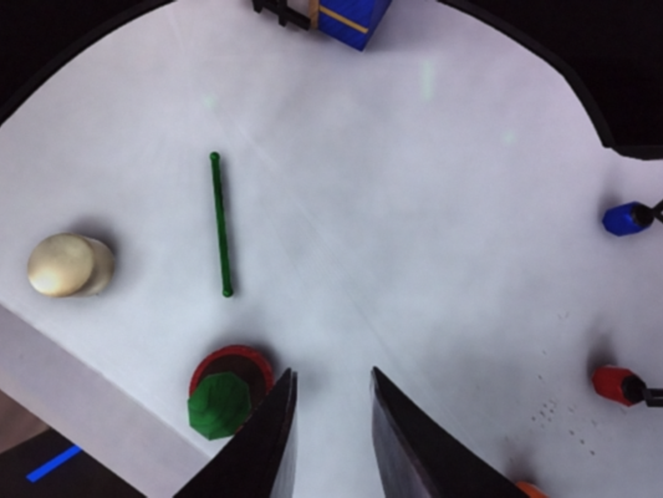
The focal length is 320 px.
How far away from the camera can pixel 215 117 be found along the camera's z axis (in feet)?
0.575

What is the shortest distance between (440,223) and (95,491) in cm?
60.1

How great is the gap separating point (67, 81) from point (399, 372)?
0.239 meters

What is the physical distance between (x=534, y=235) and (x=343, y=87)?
0.136m

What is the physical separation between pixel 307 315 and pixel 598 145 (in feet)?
0.644

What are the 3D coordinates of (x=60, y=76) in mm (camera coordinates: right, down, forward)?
(-152, -96, 171)

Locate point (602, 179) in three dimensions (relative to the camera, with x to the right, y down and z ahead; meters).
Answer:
(0.155, -0.040, 0.191)

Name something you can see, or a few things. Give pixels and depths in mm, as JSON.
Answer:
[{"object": "pole", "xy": [215, 161], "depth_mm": 166}, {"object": "blue barrel-shaped ornament", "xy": [639, 217], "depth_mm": 170}, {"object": "red barrel-shaped ornament", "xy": [610, 380], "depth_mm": 160}, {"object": "gate", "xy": [297, 20], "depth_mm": 175}]

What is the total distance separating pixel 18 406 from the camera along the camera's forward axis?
0.838m

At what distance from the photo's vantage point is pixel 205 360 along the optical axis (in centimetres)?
14.5

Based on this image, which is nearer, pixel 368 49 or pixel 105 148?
pixel 105 148

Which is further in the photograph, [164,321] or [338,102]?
[338,102]

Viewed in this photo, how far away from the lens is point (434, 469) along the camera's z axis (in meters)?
0.059

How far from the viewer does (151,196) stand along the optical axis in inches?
6.49

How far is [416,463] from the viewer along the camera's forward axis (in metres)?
0.062

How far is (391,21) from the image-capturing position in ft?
0.643

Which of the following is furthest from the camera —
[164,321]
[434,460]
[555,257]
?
[555,257]

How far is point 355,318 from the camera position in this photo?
16.5cm
